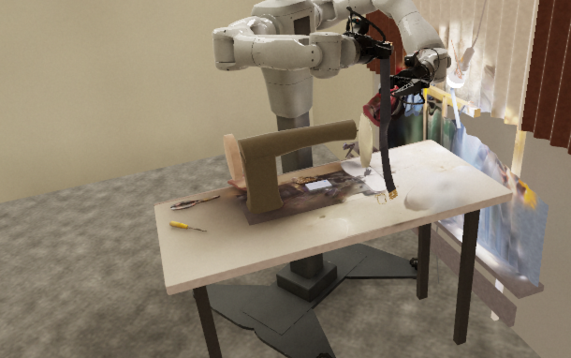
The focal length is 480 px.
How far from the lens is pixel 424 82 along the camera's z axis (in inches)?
56.17

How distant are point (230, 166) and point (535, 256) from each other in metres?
1.064

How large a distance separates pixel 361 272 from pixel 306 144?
1.006m

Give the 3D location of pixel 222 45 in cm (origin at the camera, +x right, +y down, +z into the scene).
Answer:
(-17.1, -36.0, 131.0)

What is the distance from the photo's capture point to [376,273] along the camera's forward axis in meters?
2.350

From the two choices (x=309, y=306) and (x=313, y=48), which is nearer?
(x=313, y=48)

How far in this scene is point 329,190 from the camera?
171.2 cm

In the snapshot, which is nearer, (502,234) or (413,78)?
(413,78)

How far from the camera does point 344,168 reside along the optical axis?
183.1 centimetres

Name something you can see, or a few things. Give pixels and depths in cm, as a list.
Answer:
- wooden ledge (512, 284): 170.6 cm
- dark navy strap (386, 86): 139.4 cm

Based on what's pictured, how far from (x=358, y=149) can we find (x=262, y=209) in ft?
4.241

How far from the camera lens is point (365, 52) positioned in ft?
4.022

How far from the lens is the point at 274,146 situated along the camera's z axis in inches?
61.06

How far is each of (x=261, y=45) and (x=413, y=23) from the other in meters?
0.628

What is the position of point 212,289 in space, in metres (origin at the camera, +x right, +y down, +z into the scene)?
(-0.354, 0.537, 2.361)

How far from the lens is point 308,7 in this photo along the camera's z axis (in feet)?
5.637

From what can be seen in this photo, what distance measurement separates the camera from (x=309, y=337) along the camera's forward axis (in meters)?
2.029

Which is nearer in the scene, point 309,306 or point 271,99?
point 271,99
